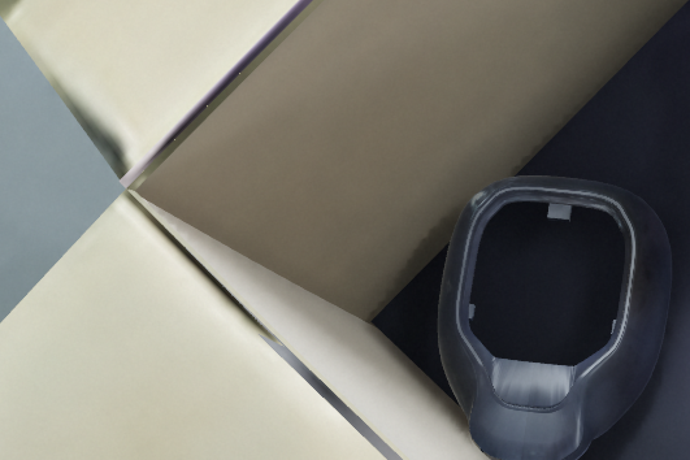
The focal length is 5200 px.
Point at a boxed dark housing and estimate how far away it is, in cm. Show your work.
Position in the image: (503, 398)
Edge pixels: (437, 317), (667, 317)
Apparent span = 667 - 437 = 230 px
Physical span ≈ 9.0 cm
Distance = focal length * physical span / apparent span = 5200 * 9.0 / 230 = 203.5 cm
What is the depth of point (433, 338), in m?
2.09
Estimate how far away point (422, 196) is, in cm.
207.1
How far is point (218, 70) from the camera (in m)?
1.88
